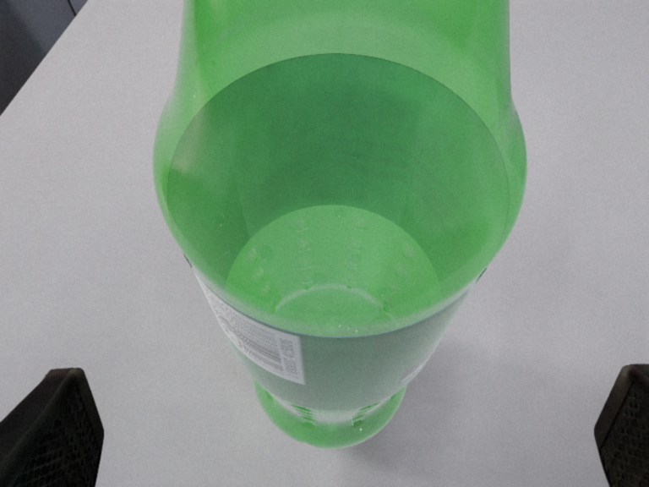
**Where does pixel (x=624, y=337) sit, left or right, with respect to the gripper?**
With the gripper as reference, pixel (x=624, y=337) sits to the right.

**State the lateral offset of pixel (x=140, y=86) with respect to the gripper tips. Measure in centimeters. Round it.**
The off-center distance of pixel (x=140, y=86) from the gripper centerline is 11 centimeters left.

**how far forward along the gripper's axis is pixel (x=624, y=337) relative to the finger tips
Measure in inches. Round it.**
Ignoring sideways offset, pixel (x=624, y=337) is ahead of the fingertips along the approach axis by 4 inches.

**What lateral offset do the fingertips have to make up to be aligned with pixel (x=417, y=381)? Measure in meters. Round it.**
The sideways correction needed to align the end effector with pixel (x=417, y=381) is 0.04 meters right.

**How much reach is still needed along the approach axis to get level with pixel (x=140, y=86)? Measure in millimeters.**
In the gripper's forward direction, the gap from the tips to pixel (x=140, y=86) measures 246 millimeters.

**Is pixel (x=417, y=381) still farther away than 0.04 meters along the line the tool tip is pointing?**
yes

